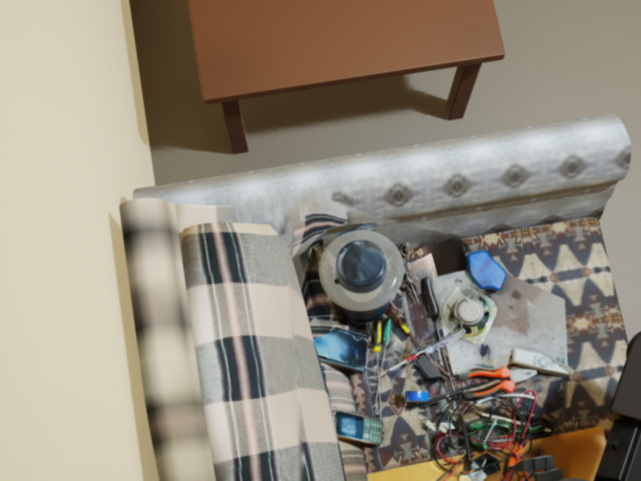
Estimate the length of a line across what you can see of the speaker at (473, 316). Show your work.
Physical size ≈ 10.5 cm
Edges: (445, 302), (491, 326)
Apparent size = √((491 − 445)² + (326 − 302)²) = 52 px
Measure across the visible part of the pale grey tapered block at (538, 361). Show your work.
Physical size ≈ 12.1 cm
Edges: (512, 353), (570, 371)
Apparent size = √((570 − 512)² + (371 − 353)²) = 61 px
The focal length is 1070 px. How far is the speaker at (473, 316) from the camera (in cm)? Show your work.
Depth = focal length × physical size / apparent size = 1070 × 10.5 / 52 = 216.1 cm
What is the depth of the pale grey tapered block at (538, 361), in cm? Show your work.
Depth = focal length × physical size / apparent size = 1070 × 12.1 / 61 = 212.2 cm
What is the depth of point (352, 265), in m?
1.971
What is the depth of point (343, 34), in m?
2.287
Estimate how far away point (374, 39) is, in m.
2.288
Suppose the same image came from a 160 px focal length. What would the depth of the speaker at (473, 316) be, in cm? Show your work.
Depth = focal length × physical size / apparent size = 160 × 10.5 / 52 = 32.3 cm
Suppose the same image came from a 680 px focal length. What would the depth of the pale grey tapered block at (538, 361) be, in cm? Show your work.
Depth = focal length × physical size / apparent size = 680 × 12.1 / 61 = 134.9 cm
